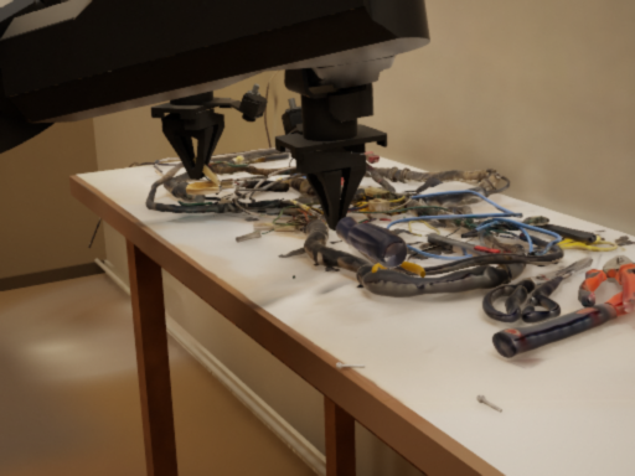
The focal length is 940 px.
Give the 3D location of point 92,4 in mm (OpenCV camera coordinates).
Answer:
(-164, -170, 682)

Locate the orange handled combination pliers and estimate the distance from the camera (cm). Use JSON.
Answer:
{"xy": [626, 279], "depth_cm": 95.5}

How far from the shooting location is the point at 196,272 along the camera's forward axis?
1130mm

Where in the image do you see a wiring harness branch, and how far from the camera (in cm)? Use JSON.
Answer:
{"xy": [402, 176], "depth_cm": 150.6}

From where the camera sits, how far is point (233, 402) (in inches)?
101.69

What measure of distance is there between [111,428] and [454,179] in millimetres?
1382

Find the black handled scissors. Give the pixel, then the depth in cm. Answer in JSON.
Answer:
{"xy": [542, 294], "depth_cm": 97.3}

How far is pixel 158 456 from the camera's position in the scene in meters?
1.70

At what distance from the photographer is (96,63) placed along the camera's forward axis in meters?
0.69

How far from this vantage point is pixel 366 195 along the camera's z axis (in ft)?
4.49

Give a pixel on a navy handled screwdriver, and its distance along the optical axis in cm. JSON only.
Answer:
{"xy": [368, 241], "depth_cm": 89.9}

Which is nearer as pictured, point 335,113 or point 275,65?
point 275,65

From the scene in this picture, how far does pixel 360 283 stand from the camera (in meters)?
1.04

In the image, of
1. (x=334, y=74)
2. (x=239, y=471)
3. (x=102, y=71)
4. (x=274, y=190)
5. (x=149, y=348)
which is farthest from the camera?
(x=239, y=471)

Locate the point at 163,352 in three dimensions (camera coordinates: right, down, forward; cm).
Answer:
(-27.2, 20.2, 165.0)

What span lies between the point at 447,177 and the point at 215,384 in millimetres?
1419

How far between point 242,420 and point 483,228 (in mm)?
1458

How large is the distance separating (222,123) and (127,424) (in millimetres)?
1450

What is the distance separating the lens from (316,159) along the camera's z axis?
931mm

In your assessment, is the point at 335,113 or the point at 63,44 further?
the point at 335,113

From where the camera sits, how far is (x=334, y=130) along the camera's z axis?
3.074 feet
